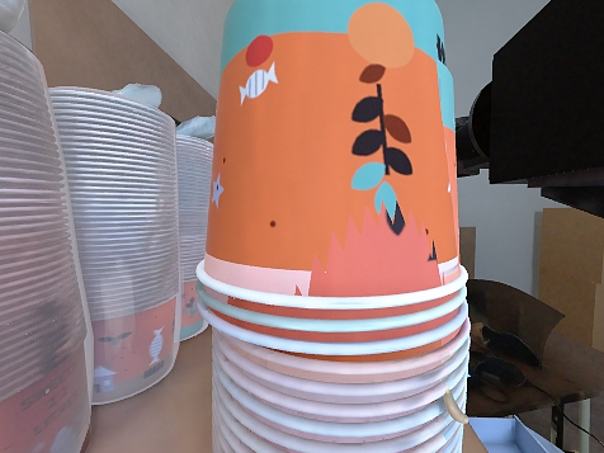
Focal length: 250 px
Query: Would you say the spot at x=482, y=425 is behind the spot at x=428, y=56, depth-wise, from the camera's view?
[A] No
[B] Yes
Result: B
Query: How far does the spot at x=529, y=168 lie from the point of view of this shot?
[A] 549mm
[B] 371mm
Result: B
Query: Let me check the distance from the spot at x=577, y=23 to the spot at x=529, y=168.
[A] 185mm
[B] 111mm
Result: A
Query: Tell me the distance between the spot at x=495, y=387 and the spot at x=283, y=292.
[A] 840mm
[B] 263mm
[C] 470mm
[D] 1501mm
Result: A
